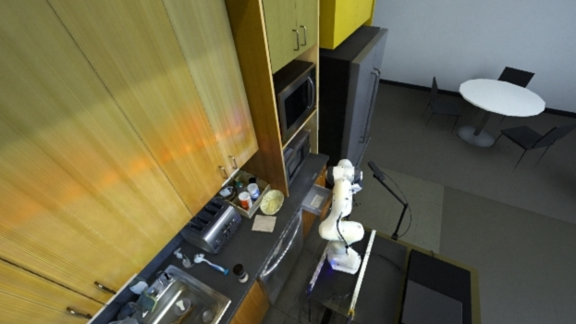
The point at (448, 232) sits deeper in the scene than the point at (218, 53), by 127.1 cm.
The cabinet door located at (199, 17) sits 96.2 cm from the camera.
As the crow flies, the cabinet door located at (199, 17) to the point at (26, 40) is 52.9 cm.
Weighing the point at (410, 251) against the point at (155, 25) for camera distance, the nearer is the point at (155, 25).
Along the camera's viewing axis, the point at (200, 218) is 162.4 cm out.
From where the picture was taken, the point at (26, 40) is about 61.3 cm away.
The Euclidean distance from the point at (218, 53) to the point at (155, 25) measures 29.6 cm.
